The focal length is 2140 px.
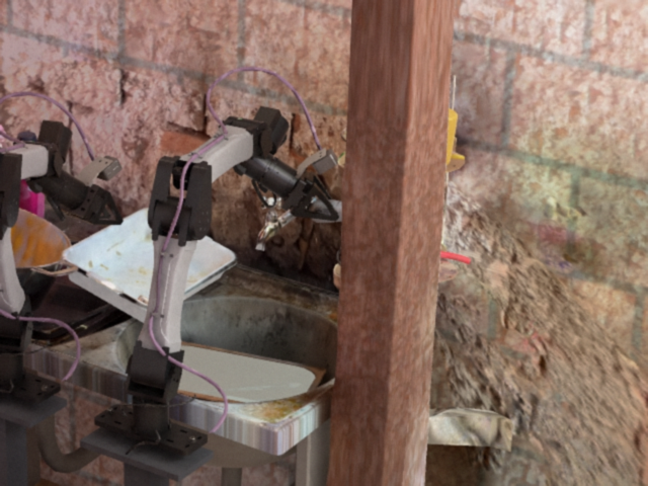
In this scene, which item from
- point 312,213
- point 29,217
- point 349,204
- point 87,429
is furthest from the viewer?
point 87,429

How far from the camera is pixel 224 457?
3907mm

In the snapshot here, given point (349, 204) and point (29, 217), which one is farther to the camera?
point (29, 217)

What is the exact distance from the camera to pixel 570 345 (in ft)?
12.986

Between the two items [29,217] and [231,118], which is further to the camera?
[29,217]

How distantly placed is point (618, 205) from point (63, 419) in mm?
1520

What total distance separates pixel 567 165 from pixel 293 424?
2.226ft

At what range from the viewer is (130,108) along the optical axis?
4341 millimetres

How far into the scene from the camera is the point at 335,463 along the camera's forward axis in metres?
3.799

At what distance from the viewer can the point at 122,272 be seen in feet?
13.906

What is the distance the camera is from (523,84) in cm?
382.4

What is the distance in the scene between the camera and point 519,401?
13.317 feet

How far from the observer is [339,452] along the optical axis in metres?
3.785

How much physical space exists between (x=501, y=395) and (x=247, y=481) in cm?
69.2

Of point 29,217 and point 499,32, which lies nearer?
point 499,32

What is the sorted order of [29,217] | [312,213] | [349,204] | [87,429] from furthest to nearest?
[87,429], [29,217], [312,213], [349,204]

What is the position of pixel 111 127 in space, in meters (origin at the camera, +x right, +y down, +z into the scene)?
(-0.435, -0.238, 4.385)

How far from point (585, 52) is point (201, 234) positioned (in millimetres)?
751

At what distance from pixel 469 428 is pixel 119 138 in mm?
948

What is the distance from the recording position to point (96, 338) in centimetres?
404.4

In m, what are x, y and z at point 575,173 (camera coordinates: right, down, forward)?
(0.451, -0.124, 3.831)

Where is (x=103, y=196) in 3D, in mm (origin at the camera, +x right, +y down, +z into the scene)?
(-407, -85, 3951)

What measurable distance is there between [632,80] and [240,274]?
3.193 feet
